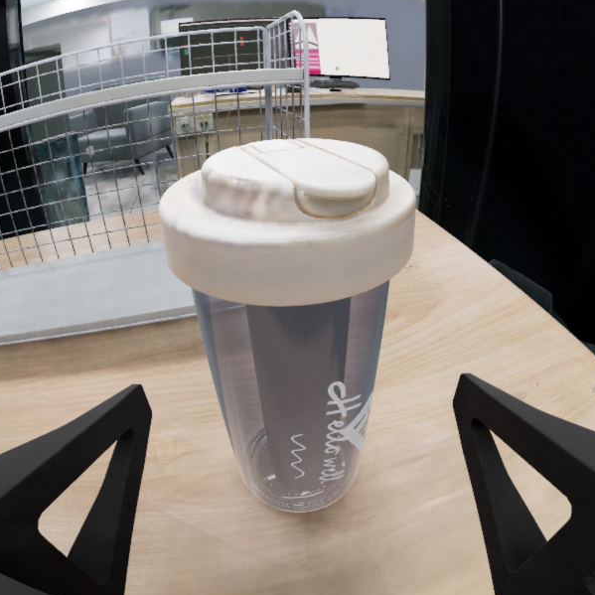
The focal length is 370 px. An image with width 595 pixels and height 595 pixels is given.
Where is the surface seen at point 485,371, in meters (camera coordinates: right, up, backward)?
(0.148, -0.061, -0.264)

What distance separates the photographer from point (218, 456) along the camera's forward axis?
0.216 metres

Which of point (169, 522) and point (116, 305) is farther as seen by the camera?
point (116, 305)

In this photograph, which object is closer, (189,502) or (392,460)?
(189,502)

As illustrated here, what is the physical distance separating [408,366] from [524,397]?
96 millimetres

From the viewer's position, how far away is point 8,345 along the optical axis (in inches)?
11.49

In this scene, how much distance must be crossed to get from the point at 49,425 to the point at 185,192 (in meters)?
0.231

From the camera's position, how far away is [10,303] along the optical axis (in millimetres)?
326

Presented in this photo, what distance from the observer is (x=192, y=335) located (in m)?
0.312

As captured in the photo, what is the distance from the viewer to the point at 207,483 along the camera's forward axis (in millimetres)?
200

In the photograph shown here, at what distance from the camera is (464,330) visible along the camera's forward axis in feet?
1.002

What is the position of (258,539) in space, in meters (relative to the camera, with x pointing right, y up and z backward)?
(-0.021, -0.132, -0.172)

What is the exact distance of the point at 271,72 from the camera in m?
0.229

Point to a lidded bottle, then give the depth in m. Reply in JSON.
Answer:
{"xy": [325, 251], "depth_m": 0.083}

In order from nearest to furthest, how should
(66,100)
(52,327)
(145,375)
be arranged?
(66,100) < (145,375) < (52,327)

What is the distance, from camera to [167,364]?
28.3cm

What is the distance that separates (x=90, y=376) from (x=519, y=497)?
29.6cm

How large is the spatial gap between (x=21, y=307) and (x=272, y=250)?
0.376 metres
